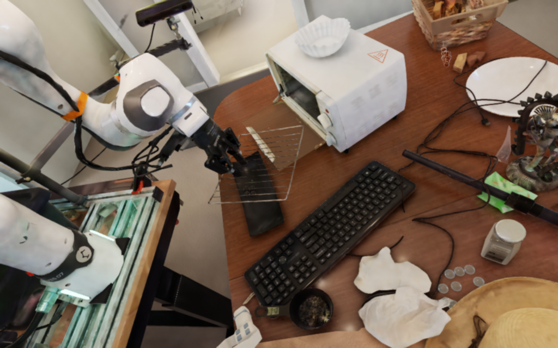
Input: From this vantage point, how far off is the ornate sculpture at 528,169? Spell it out.
Output: Sixty centimetres
Input: Please determine how far apart the black keyboard at 350,224 and the crumpled white tissue at 389,324 are. Spell it out.
Output: Twenty-two centimetres
Input: Verify: the point at 502,0 has smaller depth from the camera than the long black pole at 509,201. Return a boolean.
Output: False
Input: depth of the point at 181,277
Spell it out.
Output: Ninety-seven centimetres
Input: So how far away from us is the black keyboard at 350,224 in this picture? Spell it out.
Output: Sixty-nine centimetres
